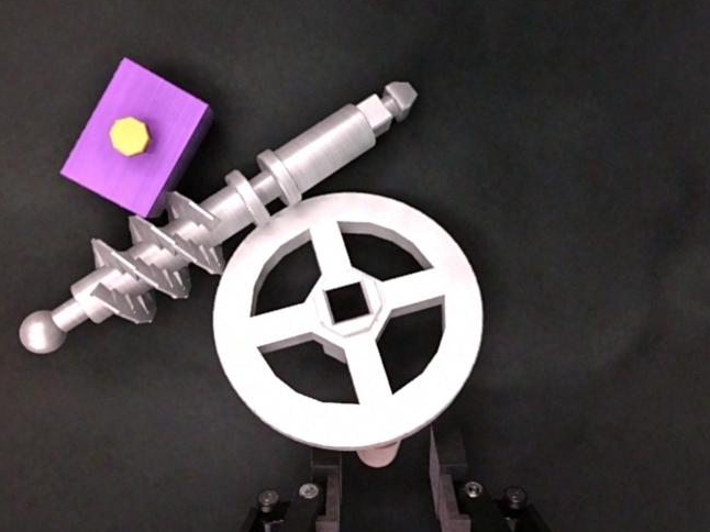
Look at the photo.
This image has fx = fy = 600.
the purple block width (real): 2.9 centimeters.
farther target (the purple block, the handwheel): The handwheel.
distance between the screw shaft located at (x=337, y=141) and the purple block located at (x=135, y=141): 5.3 centimeters.
